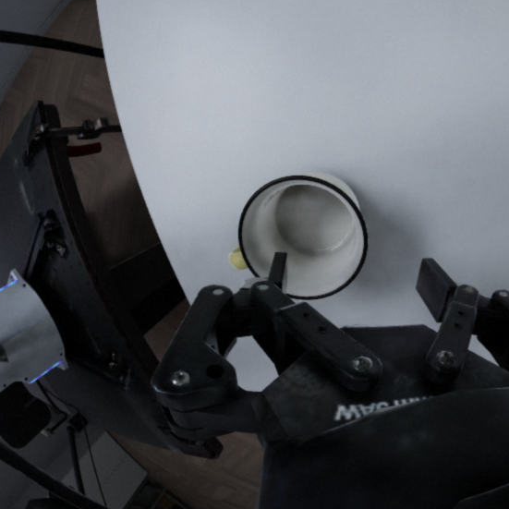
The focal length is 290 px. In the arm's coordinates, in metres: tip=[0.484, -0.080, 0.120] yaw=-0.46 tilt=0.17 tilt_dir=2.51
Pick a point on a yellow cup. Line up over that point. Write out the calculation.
Yellow cup: pixel (311, 244)
Spot straight below the gripper: (356, 220)
Gap right in the picture ≈ -0.042 m
Gap up in the picture ≈ -0.031 m
Picture right, in the arm's axes = (cos(yaw), sin(yaw)) = (cos(-0.46), sin(-0.46)) = (0.896, -0.444)
Picture up, in the arm's axes = (-sin(yaw), cos(yaw)) = (0.444, 0.896)
Move = gap right · picture right + gap up · picture up = -0.042 · (0.896, -0.444) + (-0.031) · (0.444, 0.896) = (-0.051, -0.009) m
New position = tip + move = (0.484, -0.080) + (-0.051, -0.009) = (0.433, -0.089) m
Distance to move = √((-0.051)² + (-0.009)²) = 0.052 m
Lined up to begin with (within 0.02 m)? 0.052 ≥ 0.02, so no
